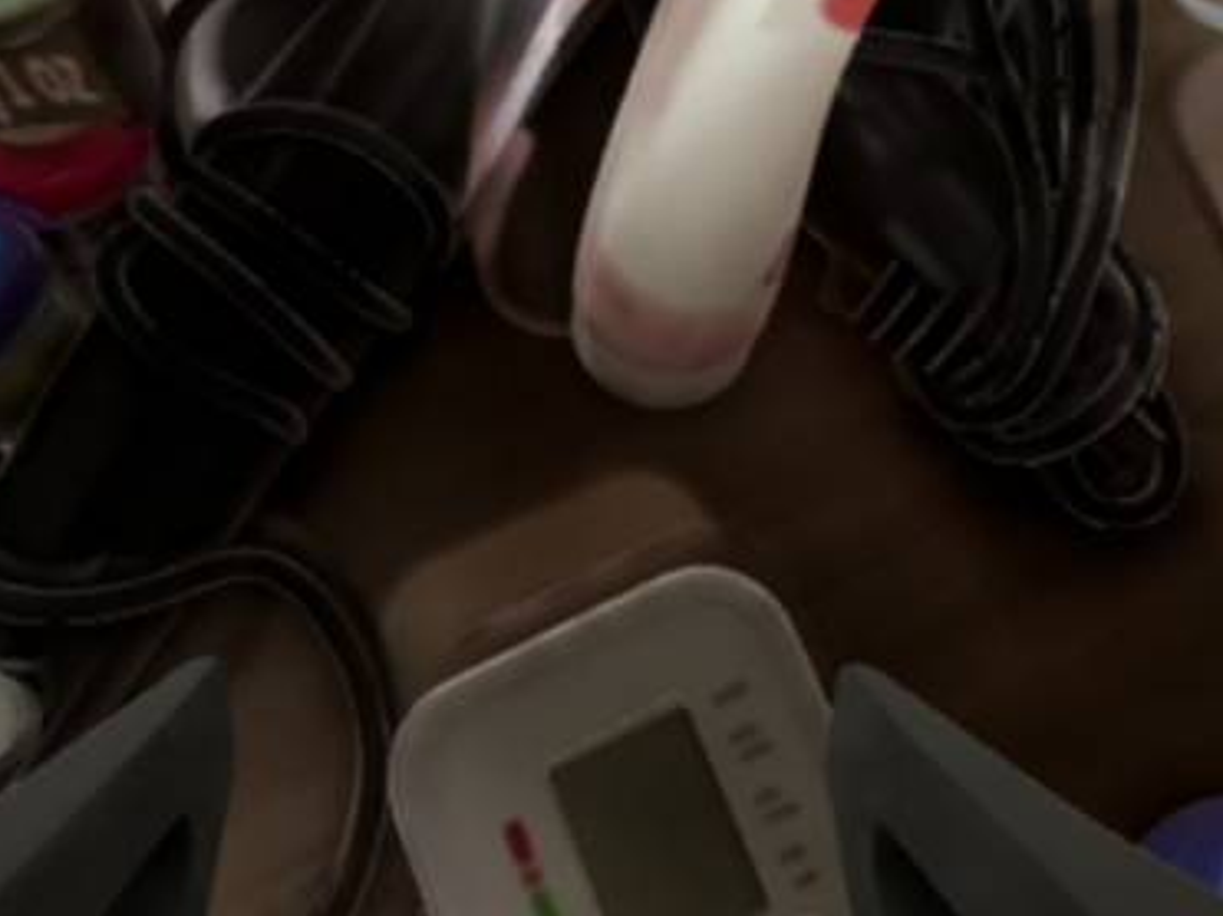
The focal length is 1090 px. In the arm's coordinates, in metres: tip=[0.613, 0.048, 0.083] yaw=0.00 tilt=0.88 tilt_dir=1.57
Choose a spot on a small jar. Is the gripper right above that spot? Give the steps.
Small jar: pixel (64, 93)
Going straight down, the gripper lands at: (526, 798)
Offset right in the picture ~ -0.103 m
Offset up in the picture ~ 0.142 m
Picture right, in the arm's axes = (cos(yaw), sin(yaw)) = (cos(0.00), sin(0.00)) = (1.000, 0.000)
Picture up, in the arm's axes = (-sin(yaw), cos(yaw)) = (0.000, 1.000)
Move = offset right * picture right + offset up * picture up = -0.103 * (1.000, 0.000) + 0.142 * (0.000, 1.000) = (-0.103, 0.142) m
Target = tip + move = (0.613, 0.048) + (-0.103, 0.142) = (0.510, 0.190) m
Distance to move = sqrt((-0.103)**2 + 0.142**2) = 0.175 m
Lined up (within 0.02 m)? 0.175 >= 0.02, so no
